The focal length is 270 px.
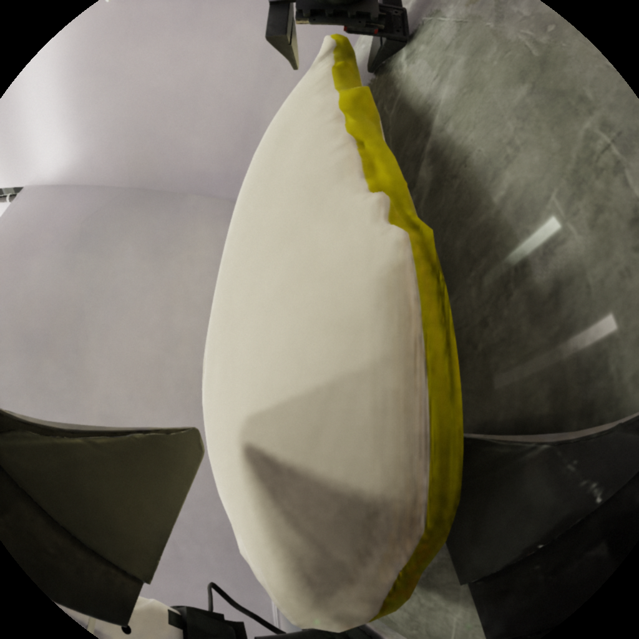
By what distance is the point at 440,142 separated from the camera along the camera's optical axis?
119 mm

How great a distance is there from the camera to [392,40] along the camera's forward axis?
145 millimetres

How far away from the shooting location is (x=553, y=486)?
0.03 metres

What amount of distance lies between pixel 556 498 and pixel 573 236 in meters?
0.08

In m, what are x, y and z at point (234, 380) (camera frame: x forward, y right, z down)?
(0.108, -0.036, 0.026)

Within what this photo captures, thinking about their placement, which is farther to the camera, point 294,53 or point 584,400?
point 294,53

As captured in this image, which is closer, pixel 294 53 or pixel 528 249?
pixel 528 249

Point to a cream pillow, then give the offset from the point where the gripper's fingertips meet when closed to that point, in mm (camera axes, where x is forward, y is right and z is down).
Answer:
[353,267], offset (-19, 13, -51)

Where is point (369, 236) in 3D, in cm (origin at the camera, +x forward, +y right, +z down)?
(6.7, 1.3, -2.2)

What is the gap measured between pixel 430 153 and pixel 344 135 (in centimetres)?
6.5

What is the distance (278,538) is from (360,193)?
0.364 feet

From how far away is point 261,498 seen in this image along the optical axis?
75mm

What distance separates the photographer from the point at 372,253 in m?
0.06

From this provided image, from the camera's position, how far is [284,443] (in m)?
0.07

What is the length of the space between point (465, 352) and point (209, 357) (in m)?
0.14

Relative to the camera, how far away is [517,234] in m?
0.08

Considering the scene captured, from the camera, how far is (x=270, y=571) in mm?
64

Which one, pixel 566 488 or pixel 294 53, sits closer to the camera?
pixel 566 488
